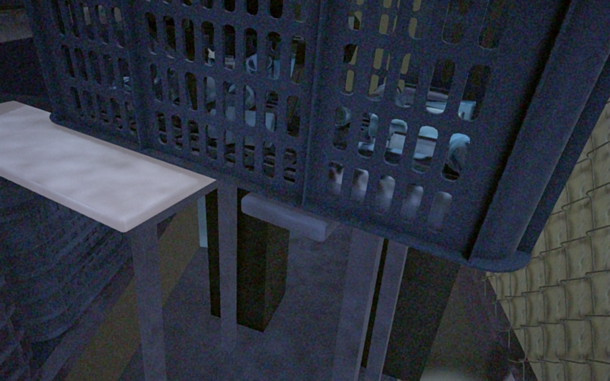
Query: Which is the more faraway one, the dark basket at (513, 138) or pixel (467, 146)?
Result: Pixel (467, 146).
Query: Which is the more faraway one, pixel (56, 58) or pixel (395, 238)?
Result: Pixel (56, 58).
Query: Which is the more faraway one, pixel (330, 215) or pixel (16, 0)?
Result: Pixel (16, 0).
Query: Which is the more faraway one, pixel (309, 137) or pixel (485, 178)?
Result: Pixel (309, 137).
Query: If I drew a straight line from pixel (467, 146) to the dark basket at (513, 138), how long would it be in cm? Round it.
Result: Around 12 cm.
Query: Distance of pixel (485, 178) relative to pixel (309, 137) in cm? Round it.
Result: Around 10 cm.
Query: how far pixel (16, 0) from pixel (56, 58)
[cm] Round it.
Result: Around 9 cm.
